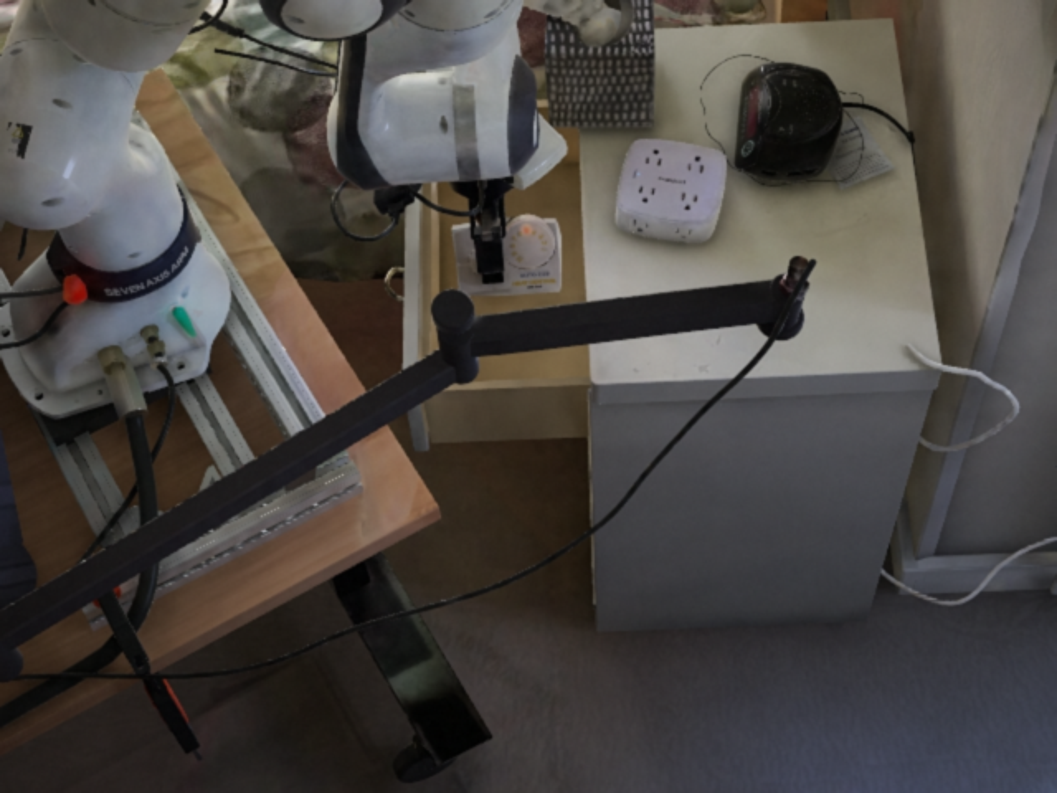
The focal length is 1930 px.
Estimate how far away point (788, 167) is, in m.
2.034
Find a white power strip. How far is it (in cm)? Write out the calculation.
Pixel: (673, 202)
Endpoints: (619, 182), (721, 199)
Size in pixels = √((721 - 619)² + (199 - 182)²) = 103 px
Actual size ≈ 10.8 cm
Depth = focal length · actual size / size in pixels = 1930 · 10.8 / 103 = 202.4 cm
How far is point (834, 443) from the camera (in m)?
2.094
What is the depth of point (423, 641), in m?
2.416
